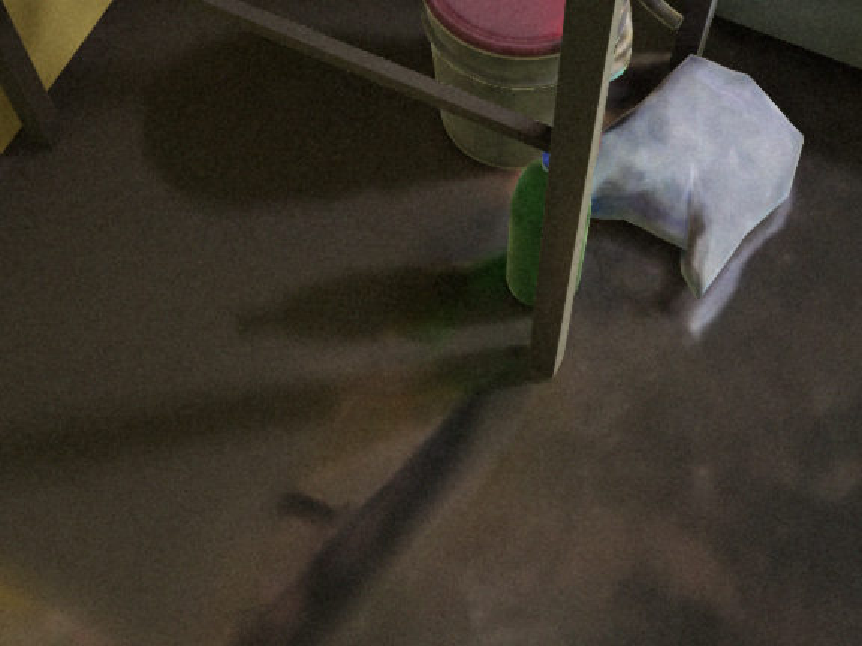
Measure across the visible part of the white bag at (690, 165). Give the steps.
Actual size: about 24.0 cm
Endpoints: (628, 111), (758, 224)
Size in pixels = sqrt((758 - 628)^2 + (224 - 111)^2) = 172 px
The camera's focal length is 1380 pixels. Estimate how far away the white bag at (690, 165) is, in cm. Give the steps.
Depth = focal length * actual size / size in pixels = 1380 * 24.0 / 172 = 192.6 cm
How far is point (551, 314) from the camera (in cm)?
170.9
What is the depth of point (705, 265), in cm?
183.9
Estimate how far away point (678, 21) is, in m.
1.871
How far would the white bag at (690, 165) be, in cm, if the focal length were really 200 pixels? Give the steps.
Depth = focal length * actual size / size in pixels = 200 * 24.0 / 172 = 27.9 cm
